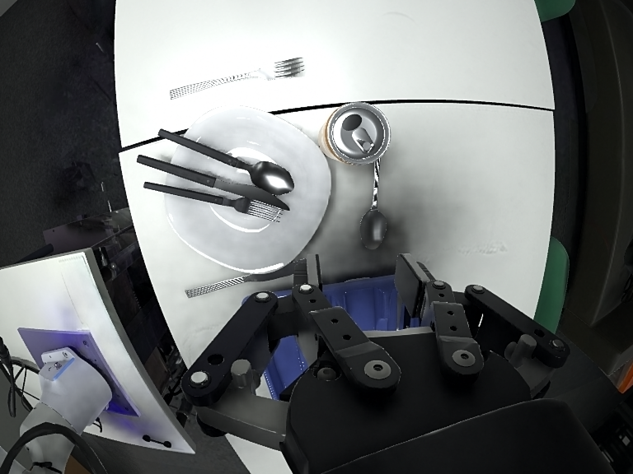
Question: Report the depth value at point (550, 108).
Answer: About 35.5 cm.

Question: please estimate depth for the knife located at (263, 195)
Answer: About 36.9 cm.

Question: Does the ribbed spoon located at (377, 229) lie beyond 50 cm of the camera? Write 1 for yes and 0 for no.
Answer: 0

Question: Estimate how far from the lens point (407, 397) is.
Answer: About 6.4 cm.

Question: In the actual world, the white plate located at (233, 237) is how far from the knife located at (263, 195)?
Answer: About 7.7 cm.

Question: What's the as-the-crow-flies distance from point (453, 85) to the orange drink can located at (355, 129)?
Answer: About 24.5 cm.

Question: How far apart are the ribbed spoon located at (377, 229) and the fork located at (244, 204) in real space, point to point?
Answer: About 19.3 cm.

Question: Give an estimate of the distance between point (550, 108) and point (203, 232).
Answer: About 62.3 cm.

